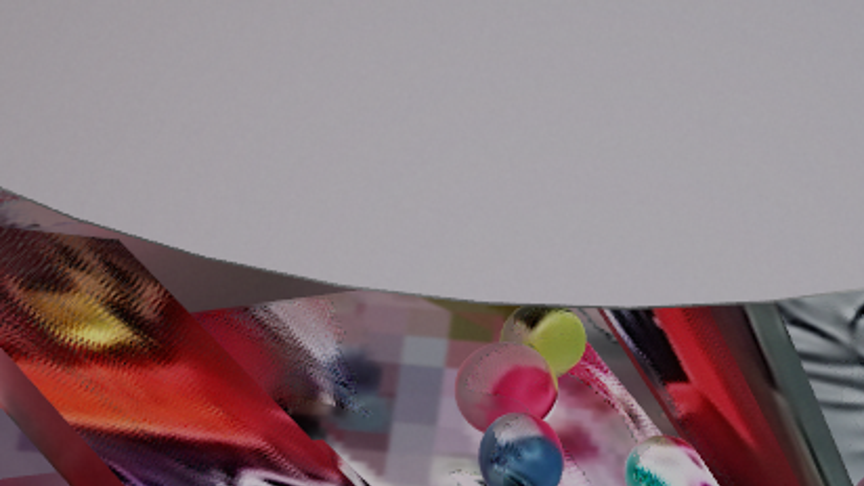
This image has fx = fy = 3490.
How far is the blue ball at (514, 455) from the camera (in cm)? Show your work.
Real span ≈ 4.6 cm
Edge pixels: (478, 455), (564, 455)
Span in pixels = 564 - 478 = 86 px
Depth = focal length × real span / span in pixels = 3490 × 4.6 / 86 = 186.7 cm
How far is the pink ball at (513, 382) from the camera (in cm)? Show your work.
Real span ≈ 5.6 cm
Edge pixels: (455, 394), (555, 374)
Span in pixels = √((555 - 455)² + (394 - 374)²) = 102 px
Depth = focal length × real span / span in pixels = 3490 × 5.6 / 102 = 191.6 cm
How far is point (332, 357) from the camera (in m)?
1.967
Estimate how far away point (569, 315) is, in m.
1.945
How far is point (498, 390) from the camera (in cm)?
189.0
